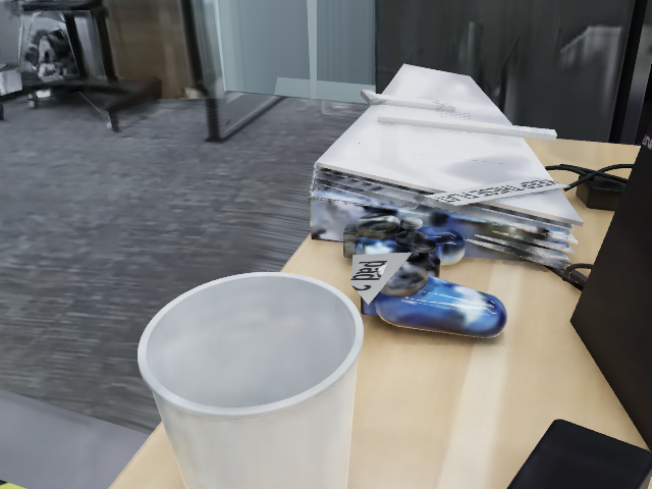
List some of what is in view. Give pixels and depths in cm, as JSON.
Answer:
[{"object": "white strips", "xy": [435, 123], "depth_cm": 64.4}, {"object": "white printed strip", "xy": [465, 197], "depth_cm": 53.1}, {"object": "white cup", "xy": [276, 358], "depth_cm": 34.6}]

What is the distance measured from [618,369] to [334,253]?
25.9cm

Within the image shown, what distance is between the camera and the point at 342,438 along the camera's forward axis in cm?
28.7

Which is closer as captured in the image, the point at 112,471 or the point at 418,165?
the point at 418,165

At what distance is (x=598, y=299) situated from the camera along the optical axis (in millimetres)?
425

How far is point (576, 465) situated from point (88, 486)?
1.605 metres

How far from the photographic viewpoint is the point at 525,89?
3.337 ft

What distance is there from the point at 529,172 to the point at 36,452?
1.645 meters

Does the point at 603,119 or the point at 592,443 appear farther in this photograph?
the point at 603,119

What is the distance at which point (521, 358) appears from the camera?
1.441ft

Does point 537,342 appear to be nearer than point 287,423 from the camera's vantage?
No

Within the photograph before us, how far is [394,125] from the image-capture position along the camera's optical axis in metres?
0.645

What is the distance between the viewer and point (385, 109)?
0.679 m

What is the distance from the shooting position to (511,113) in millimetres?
1040

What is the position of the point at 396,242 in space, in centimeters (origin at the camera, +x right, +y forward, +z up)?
(5.9, 51.9, 0.1)

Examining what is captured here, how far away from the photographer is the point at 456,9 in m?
0.982

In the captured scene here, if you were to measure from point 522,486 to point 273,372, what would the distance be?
14.0cm

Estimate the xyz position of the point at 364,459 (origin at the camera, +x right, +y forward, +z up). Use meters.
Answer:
(0.022, 0.366, -0.126)
